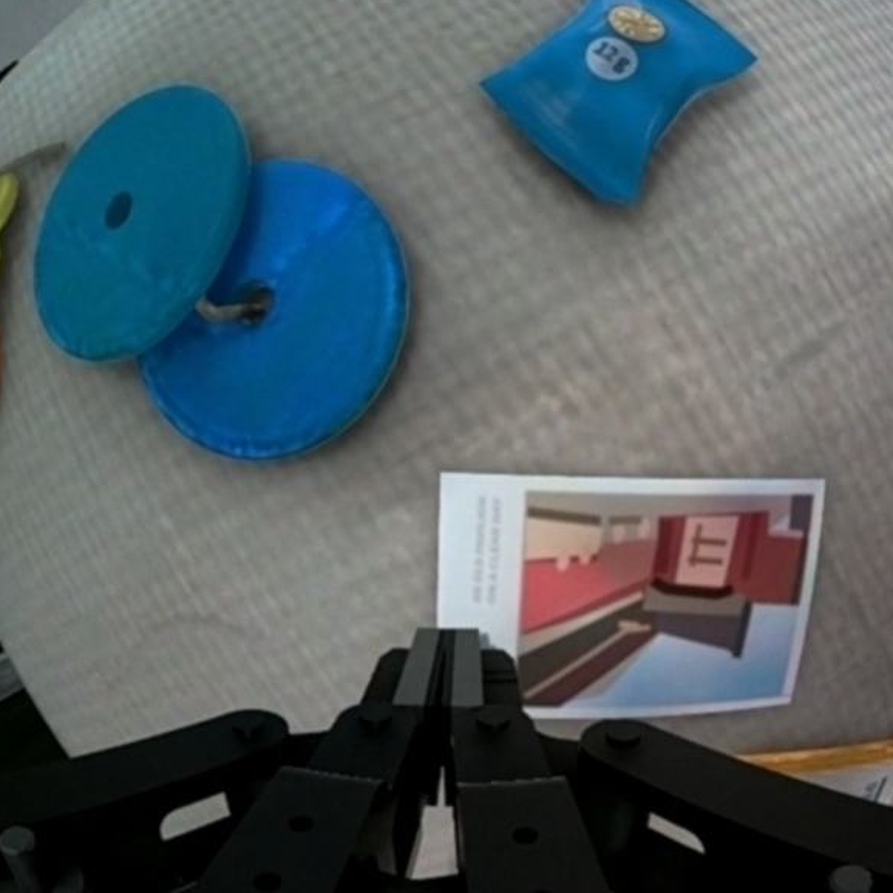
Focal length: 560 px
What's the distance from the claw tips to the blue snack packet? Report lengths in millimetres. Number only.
198
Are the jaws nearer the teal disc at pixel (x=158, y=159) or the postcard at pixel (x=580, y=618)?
postcard
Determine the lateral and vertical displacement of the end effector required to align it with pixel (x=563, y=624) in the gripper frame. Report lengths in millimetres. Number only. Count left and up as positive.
(-36, -19)
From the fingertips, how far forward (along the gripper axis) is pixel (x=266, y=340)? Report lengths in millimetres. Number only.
72
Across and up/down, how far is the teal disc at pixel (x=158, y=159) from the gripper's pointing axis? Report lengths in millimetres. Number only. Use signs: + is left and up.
(116, 154)
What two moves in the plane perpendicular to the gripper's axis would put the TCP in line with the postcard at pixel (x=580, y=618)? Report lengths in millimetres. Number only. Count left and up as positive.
(-42, -16)
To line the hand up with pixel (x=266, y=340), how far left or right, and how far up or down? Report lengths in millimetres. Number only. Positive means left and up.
(66, 81)
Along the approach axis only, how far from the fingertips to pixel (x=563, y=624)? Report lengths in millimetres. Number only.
77
